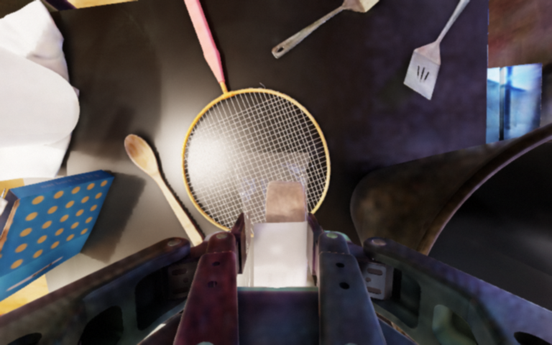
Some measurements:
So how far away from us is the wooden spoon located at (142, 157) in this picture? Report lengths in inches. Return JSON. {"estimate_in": 15.6}
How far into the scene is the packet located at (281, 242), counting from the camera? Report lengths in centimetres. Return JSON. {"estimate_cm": 11.2}
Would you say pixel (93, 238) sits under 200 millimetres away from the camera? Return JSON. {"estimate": false}
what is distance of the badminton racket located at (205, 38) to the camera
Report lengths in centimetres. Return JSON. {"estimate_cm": 35.2}
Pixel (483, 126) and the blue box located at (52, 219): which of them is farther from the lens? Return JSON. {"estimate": "pixel (483, 126)"}
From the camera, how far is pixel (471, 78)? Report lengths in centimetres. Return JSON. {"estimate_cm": 36.2}
